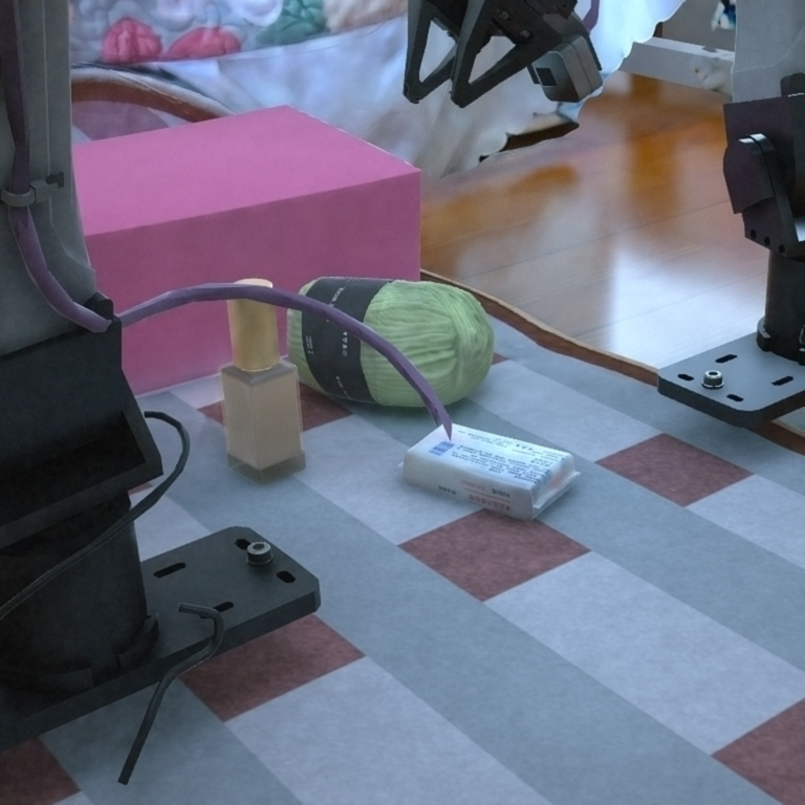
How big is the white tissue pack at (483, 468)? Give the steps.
True size ~ 8.4 cm
Opposite edges: (410, 449), (564, 491)
Apparent size = sqrt((564 - 410)**2 + (491 - 449)**2) = 160 px
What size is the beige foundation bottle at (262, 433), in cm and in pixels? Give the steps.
True size ~ 6.4 cm
Opposite edges: (257, 371), (267, 484)
Apparent size = sqrt((267 - 257)**2 + (484 - 371)**2) = 113 px
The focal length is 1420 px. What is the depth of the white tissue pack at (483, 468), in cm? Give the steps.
Distance from the camera = focal length * true size / apparent size = 1420 * 8.4 / 160 = 74.5 cm
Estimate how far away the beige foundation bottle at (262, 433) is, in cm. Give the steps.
Distance from the camera = focal length * true size / apparent size = 1420 * 6.4 / 113 = 80.4 cm
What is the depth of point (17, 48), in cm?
43.1
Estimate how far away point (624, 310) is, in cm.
98.9
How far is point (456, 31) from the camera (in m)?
1.00
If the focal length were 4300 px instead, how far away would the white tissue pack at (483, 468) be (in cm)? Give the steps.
Distance from the camera = focal length * true size / apparent size = 4300 * 8.4 / 160 = 225.8 cm
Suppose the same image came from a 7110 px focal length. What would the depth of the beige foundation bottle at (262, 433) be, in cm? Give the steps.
Distance from the camera = focal length * true size / apparent size = 7110 * 6.4 / 113 = 402.7 cm
